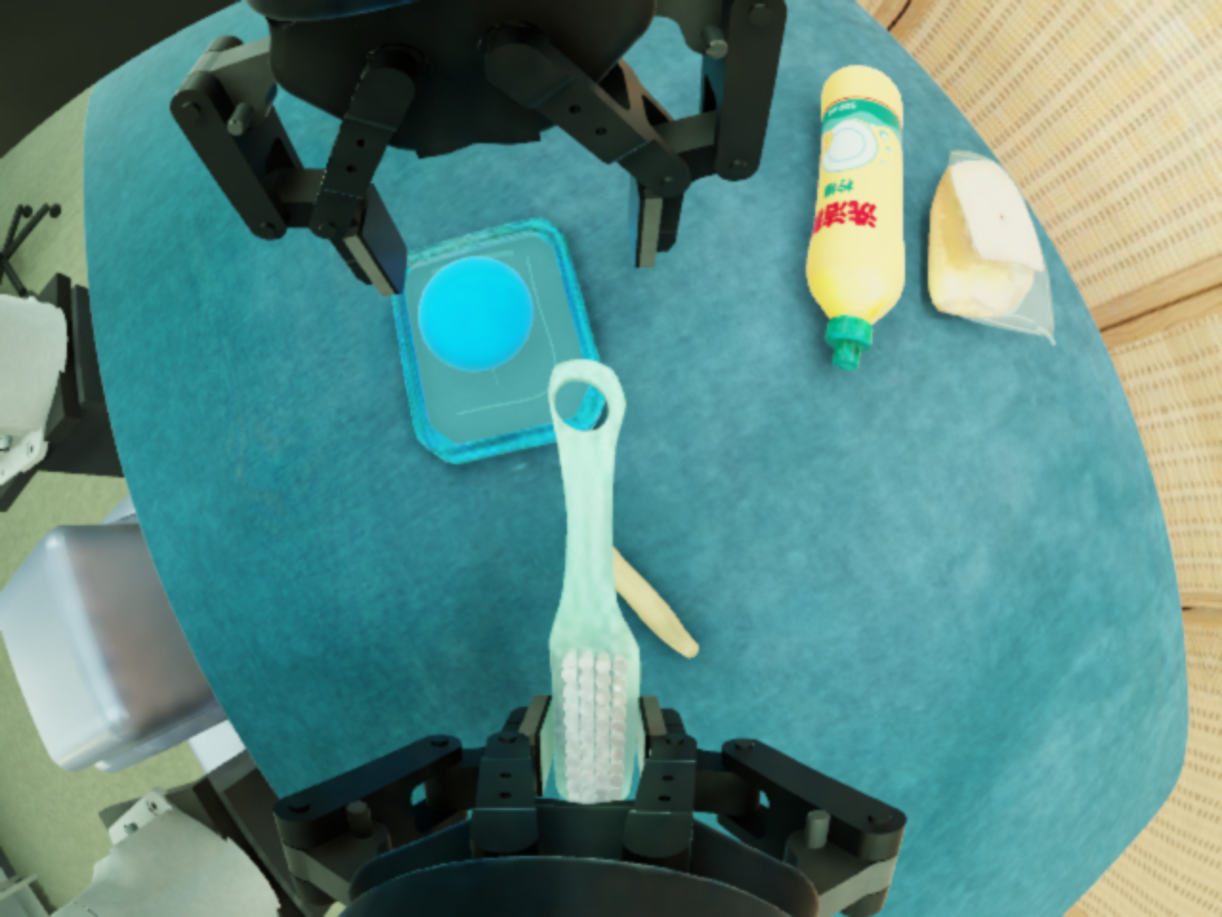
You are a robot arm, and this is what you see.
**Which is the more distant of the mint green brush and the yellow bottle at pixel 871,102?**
The yellow bottle

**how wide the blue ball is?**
Approx. 59 mm

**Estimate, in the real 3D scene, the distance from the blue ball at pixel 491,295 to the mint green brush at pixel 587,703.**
Approx. 186 mm

